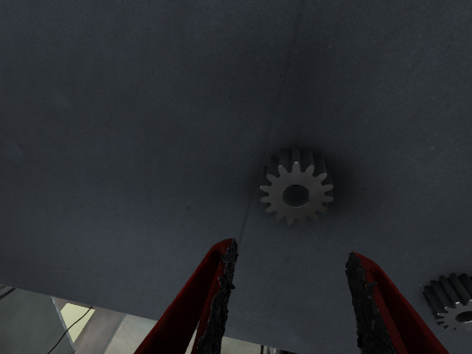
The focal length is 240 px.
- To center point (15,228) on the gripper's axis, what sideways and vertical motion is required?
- 23.9cm left, 5.1cm down
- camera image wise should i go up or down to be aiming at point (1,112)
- up
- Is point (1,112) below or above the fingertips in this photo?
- above
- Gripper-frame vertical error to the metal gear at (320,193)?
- 1.0cm up
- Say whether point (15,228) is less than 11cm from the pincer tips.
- no
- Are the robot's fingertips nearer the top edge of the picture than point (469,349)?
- yes
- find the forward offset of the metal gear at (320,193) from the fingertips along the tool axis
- 4.6cm
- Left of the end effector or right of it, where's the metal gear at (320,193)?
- right
